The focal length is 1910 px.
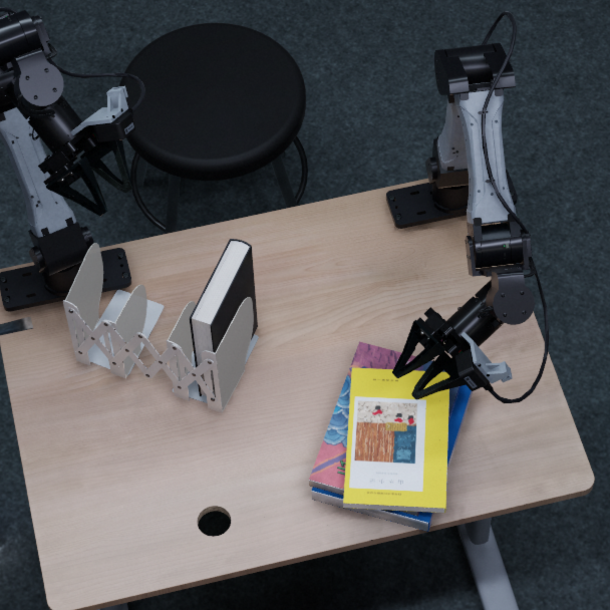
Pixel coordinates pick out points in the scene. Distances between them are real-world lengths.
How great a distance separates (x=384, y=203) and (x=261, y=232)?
0.664 feet

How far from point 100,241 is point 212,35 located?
0.52 metres

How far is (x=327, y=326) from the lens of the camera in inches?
114.26

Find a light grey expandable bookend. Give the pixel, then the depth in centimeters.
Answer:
(122, 335), 277.9 centimeters

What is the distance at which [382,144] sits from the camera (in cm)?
392.1

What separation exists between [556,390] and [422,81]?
1326mm

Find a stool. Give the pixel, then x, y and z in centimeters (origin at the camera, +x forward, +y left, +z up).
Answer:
[212, 95], at (344.6, 16.8, 37.8)

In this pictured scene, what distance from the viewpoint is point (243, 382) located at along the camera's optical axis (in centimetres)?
285.1

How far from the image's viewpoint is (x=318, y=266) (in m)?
2.96

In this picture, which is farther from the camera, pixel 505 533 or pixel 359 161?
pixel 359 161

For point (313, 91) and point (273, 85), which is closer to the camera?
point (273, 85)

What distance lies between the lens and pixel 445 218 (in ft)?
9.82

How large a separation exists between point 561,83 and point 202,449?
1544 millimetres

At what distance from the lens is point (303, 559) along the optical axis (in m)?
2.70

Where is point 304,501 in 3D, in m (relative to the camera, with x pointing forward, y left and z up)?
(2.740, 0.001, -0.282)

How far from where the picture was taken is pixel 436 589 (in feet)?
11.09

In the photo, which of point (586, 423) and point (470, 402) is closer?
point (470, 402)

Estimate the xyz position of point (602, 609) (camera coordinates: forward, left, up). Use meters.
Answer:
(3.352, -0.522, -0.535)

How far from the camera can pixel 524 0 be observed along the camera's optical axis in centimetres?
412.5
